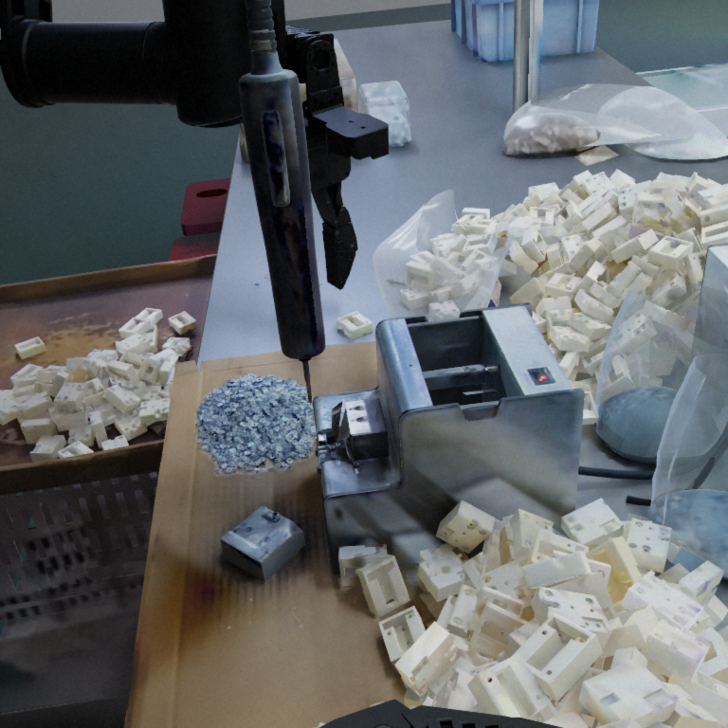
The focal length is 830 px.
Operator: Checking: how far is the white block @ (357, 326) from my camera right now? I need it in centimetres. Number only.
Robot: 94.4
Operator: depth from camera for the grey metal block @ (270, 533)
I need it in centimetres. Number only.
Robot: 63.7
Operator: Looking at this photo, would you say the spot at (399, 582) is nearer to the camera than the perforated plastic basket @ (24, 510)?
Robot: yes
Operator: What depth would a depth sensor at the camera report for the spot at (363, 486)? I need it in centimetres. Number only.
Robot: 58.9
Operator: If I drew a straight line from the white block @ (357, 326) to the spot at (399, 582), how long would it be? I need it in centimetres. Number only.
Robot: 40.4
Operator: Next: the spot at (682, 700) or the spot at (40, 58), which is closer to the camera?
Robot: spot at (682, 700)
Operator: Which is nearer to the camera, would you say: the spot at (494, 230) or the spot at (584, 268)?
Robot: spot at (584, 268)
